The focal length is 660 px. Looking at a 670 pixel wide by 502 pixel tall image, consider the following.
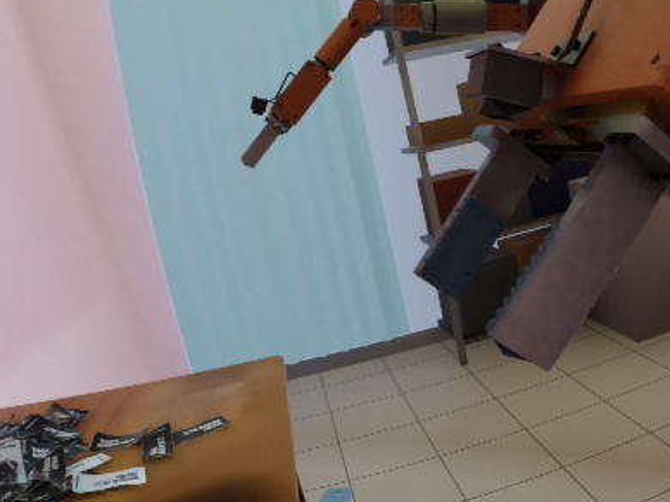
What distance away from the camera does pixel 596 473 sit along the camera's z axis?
1.679 meters

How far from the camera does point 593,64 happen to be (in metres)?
0.211

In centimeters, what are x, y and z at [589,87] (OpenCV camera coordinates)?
(8.6, -5.4, 20.4)

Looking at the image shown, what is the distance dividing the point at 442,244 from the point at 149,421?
2.234 feet

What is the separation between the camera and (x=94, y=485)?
2.179 ft

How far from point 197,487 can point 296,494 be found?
4.50 inches

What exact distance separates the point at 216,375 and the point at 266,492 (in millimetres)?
413

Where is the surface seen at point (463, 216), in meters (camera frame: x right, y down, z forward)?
(0.057, -0.015, 0.288)

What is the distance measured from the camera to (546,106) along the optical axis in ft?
0.802

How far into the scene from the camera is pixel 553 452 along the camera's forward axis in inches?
73.37

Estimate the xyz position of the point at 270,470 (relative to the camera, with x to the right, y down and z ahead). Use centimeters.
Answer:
(-6.8, 22.8, 65.3)

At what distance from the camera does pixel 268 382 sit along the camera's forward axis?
36.36 inches

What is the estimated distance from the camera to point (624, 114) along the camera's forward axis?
0.180 metres

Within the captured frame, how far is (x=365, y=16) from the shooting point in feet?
3.163

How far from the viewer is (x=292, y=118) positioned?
908 mm
